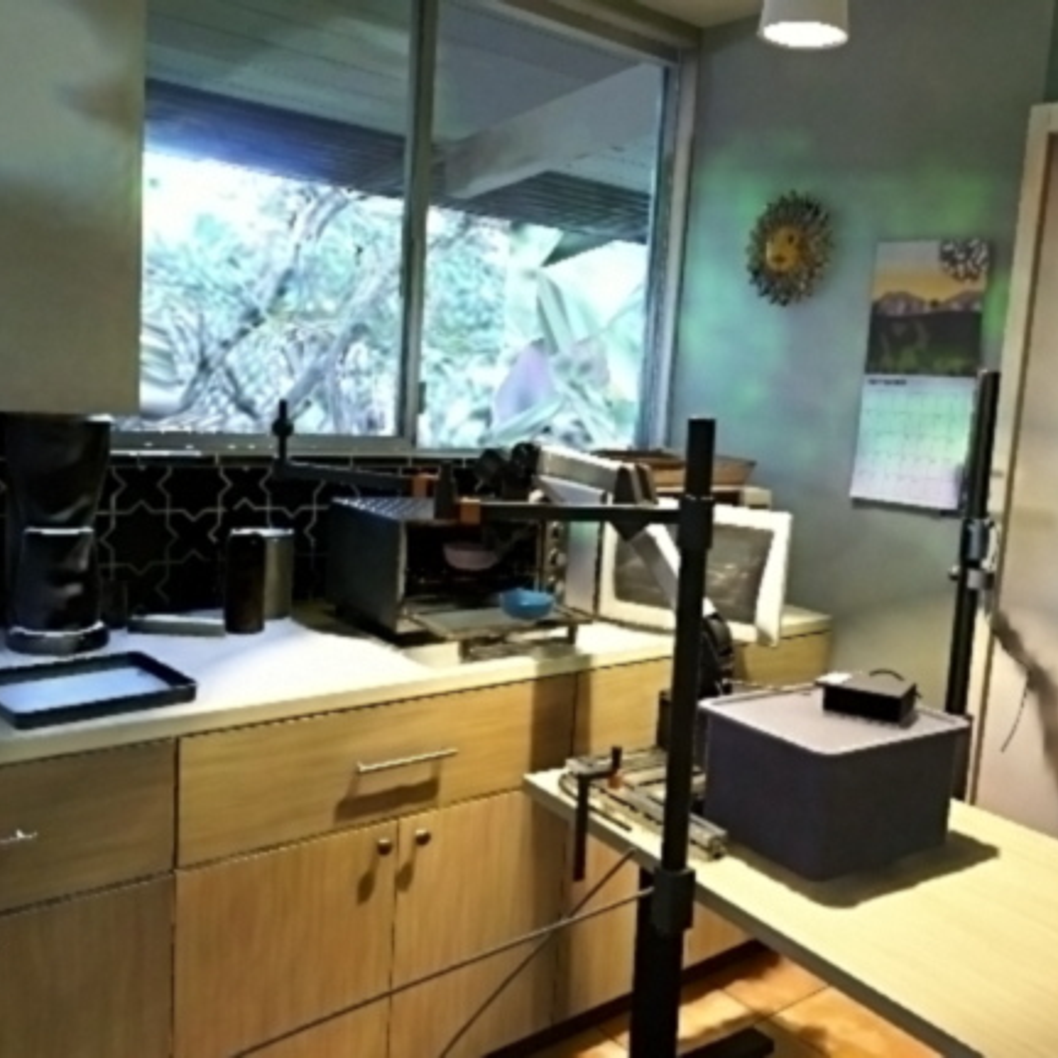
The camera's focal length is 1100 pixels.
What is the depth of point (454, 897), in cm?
209.6
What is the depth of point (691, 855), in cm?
165.8
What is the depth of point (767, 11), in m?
1.717
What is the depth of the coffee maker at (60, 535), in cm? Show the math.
Actual size ≈ 15.4 cm
Edges: (4, 535), (94, 535)
Size in pixels = 94 - 4 = 90 px
Depth = focal length · actual size / size in pixels = 1100 · 15.4 / 90 = 188.2 cm
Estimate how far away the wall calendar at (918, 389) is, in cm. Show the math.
Actual size ≈ 60.7 cm
Edges: (906, 503), (935, 240)
Size in pixels = √((935 - 906)² + (503 - 240)²) = 265 px
Depth = focal length · actual size / size in pixels = 1100 · 60.7 / 265 = 252.0 cm
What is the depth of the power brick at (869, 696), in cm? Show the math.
Actual size ≈ 15.4 cm
Edges: (822, 688), (915, 705)
Size in pixels = √((915 - 822)² + (705 - 688)²) = 95 px
Depth = focal length · actual size / size in pixels = 1100 · 15.4 / 95 = 178.3 cm
